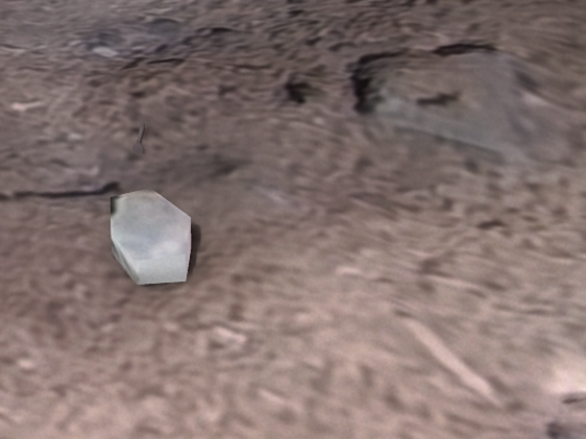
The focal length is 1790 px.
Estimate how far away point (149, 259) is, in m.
0.719
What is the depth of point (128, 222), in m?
0.737
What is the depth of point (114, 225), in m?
0.737
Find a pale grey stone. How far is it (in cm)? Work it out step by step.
Position in the image: (164, 243)
Endpoints: (111, 236), (190, 236)
Apparent size = 190 - 111 = 79 px
Physical size ~ 3.3 cm
Distance = focal length * physical size / apparent size = 1790 * 3.3 / 79 = 74.8 cm
